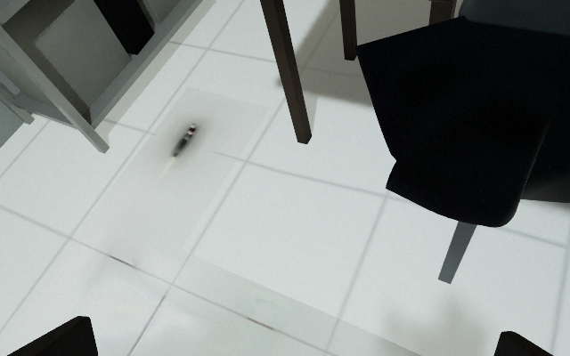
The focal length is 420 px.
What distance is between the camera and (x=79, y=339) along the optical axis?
0.323ft

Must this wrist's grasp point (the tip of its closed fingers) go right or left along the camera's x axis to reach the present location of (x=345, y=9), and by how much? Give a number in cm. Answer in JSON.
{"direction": "right", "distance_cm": 18.3}

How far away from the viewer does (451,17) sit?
0.741m

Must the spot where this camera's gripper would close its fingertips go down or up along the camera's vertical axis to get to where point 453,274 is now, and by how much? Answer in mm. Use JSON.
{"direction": "down", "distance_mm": 170}

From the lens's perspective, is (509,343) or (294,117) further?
(294,117)

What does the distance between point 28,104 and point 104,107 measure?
319mm

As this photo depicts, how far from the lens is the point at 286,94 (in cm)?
115.1

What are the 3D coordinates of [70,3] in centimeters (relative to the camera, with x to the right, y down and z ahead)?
(-64.2, -52.4, 127.1)

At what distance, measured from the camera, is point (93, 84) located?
4.674 ft

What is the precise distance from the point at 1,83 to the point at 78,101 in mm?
363

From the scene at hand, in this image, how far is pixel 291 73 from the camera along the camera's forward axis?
3.515 feet

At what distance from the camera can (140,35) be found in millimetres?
1524

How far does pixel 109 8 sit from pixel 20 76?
354mm

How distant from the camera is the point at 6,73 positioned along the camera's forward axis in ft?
4.610

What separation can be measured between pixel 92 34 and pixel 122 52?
13.7 cm

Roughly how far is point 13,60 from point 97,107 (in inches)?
13.14

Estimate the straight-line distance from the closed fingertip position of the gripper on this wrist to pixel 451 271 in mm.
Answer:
904

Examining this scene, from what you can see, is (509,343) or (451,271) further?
(451,271)

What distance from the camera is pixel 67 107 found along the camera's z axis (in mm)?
1278

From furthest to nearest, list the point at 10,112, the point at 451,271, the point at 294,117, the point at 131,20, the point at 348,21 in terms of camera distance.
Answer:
the point at 10,112 > the point at 131,20 > the point at 348,21 > the point at 294,117 > the point at 451,271

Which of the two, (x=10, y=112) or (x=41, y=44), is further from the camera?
(x=10, y=112)

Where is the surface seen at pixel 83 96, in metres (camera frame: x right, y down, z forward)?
(-0.667, -0.269, 1.403)

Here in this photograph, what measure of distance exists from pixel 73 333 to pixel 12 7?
125.8cm

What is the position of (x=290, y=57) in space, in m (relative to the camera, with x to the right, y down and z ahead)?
(0.014, -0.296, 1.040)

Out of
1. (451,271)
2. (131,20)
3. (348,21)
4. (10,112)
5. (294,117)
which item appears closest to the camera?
(451,271)

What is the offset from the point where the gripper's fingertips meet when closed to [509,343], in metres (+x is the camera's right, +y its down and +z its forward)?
(0.050, -0.003, -0.008)

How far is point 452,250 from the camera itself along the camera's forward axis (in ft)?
2.734
